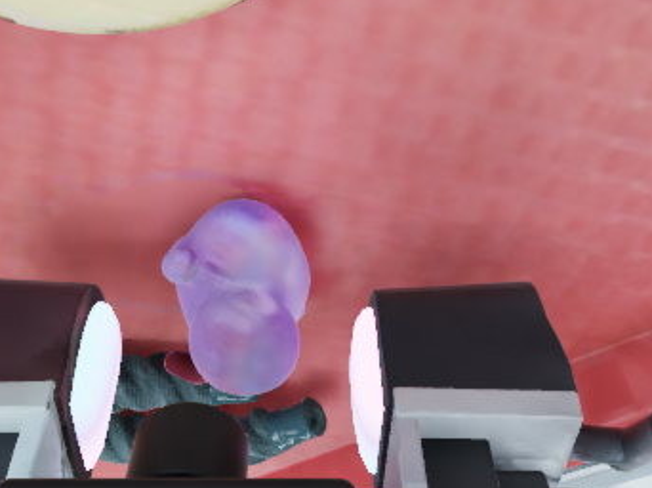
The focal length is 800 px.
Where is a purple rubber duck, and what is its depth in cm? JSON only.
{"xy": [244, 319], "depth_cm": 13.5}
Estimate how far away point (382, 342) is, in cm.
12.2
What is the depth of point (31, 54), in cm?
13.4
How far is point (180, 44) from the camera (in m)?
0.13
